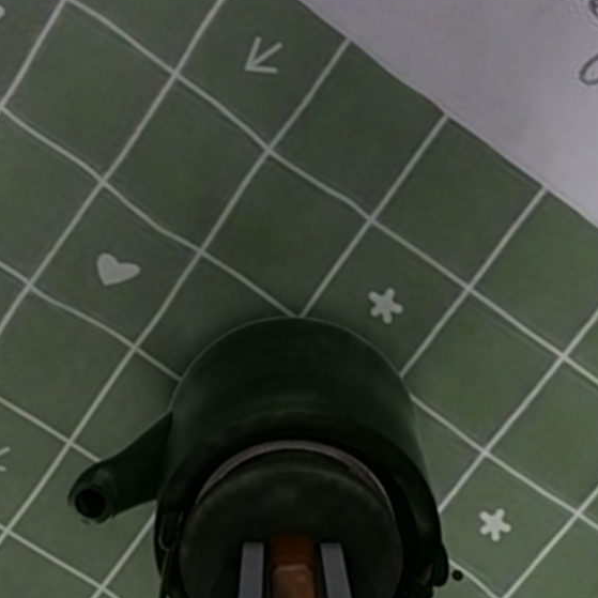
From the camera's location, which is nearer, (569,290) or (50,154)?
(50,154)

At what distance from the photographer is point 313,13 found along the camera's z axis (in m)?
0.146

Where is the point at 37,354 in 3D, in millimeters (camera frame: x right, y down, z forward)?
(-106, 20, 174)

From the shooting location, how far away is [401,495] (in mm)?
131

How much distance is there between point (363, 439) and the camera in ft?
0.395

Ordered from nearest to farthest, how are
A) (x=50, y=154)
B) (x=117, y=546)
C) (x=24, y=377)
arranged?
1. (x=50, y=154)
2. (x=24, y=377)
3. (x=117, y=546)

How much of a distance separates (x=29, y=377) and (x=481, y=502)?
0.192 metres

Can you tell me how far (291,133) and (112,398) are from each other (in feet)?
0.419

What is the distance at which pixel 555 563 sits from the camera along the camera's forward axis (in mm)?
211

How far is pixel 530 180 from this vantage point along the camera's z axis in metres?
0.168

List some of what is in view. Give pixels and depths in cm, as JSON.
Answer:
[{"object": "dark green pot", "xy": [224, 403], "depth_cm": 12.8}]

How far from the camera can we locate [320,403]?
0.122 metres

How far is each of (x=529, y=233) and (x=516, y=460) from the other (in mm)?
93

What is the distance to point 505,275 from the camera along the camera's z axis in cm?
17.7

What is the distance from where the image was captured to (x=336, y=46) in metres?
0.150

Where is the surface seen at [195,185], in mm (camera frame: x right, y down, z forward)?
(-41, -45, 160)

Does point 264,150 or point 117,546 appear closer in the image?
point 264,150

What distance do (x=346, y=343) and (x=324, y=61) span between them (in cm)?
10.3
